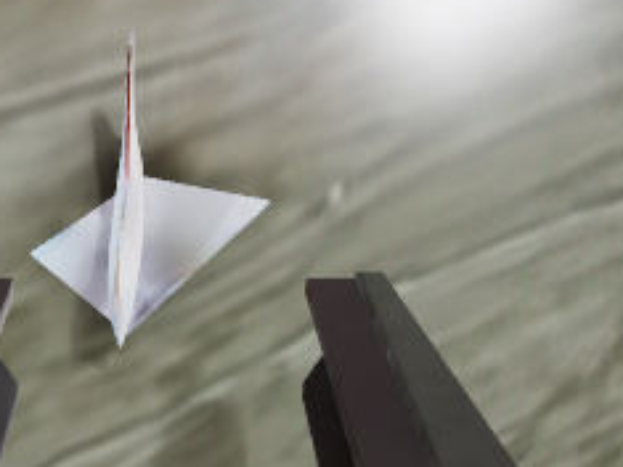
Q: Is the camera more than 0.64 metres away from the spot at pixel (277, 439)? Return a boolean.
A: False
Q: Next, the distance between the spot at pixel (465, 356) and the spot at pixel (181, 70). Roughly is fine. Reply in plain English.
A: 0.08 metres
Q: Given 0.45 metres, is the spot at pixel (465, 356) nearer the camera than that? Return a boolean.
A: True
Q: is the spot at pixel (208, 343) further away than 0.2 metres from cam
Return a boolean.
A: True
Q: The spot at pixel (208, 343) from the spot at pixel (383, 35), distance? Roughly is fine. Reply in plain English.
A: Looks like 0.07 metres.
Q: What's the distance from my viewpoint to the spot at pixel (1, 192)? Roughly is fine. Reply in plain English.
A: Depth: 0.25 metres.
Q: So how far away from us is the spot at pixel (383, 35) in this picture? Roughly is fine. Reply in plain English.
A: I'd estimate 0.26 metres.
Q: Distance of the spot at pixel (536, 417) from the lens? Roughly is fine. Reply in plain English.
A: I'd estimate 0.26 metres.
